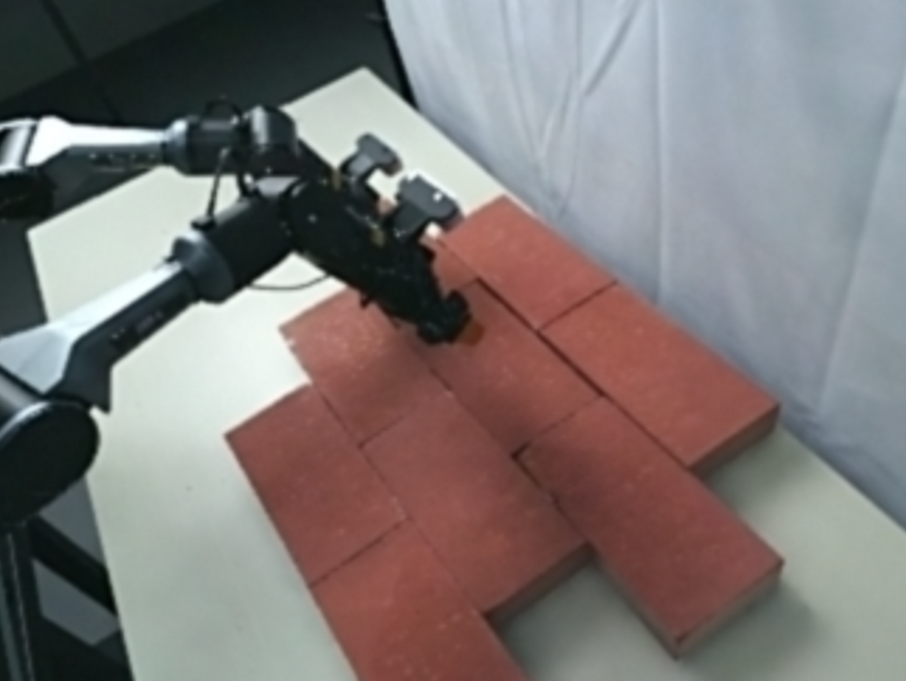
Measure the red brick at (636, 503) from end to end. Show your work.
Real size: about 24.0 cm
Endpoints: (564, 419), (733, 616)
Apparent size = sqrt((733 - 564)^2 + (616 - 419)^2) = 260 px
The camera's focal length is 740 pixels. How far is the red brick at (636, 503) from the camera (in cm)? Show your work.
Distance from the camera = focal length * real size / apparent size = 740 * 24.0 / 260 = 68.3 cm
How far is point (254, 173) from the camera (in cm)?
77.4
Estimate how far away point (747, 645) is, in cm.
63.7
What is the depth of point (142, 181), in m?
1.349
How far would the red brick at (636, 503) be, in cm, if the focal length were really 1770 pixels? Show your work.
Distance from the camera = focal length * real size / apparent size = 1770 * 24.0 / 260 = 163.4 cm
